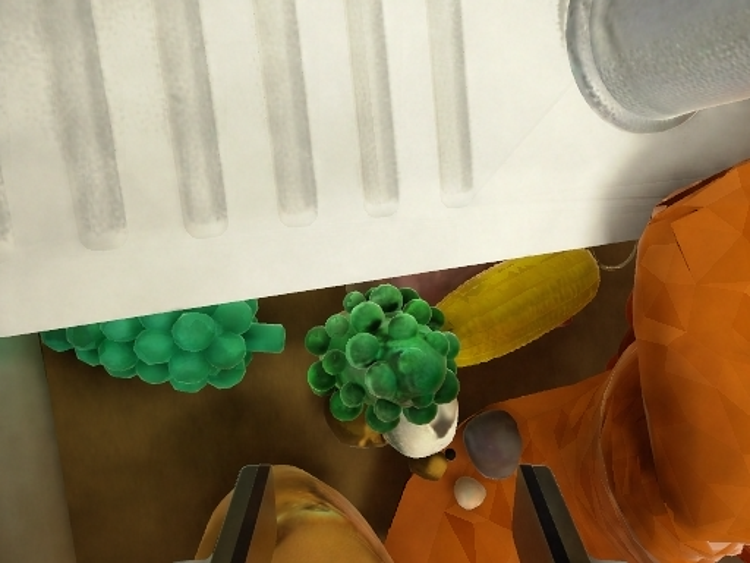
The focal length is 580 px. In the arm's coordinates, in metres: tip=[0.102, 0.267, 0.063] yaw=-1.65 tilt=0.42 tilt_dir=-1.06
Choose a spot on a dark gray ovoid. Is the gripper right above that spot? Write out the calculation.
Dark gray ovoid: pixel (494, 427)
Where the gripper would land: (306, 387)
Offset right in the picture ≈ 0.054 m
Offset up in the picture ≈ -0.005 m
Picture right, in the arm's axes = (cos(yaw), sin(yaw)) = (cos(-1.65), sin(-1.65)) = (-0.079, -0.997)
Picture up, in the arm's axes = (-sin(yaw), cos(yaw)) = (0.997, -0.079)
Move = offset right × picture right + offset up × picture up = 0.054 × (-0.079, -0.997) + (-0.005) × (0.997, -0.079) = (-0.009, -0.053) m
Goal = tip + move = (0.102, 0.267) + (-0.009, -0.053) = (0.093, 0.214) m
Length of the move = √((-0.009)² + (-0.053)²) = 0.054 m
Lined up (within 0.02 m)? 0.054 ≥ 0.02, so no
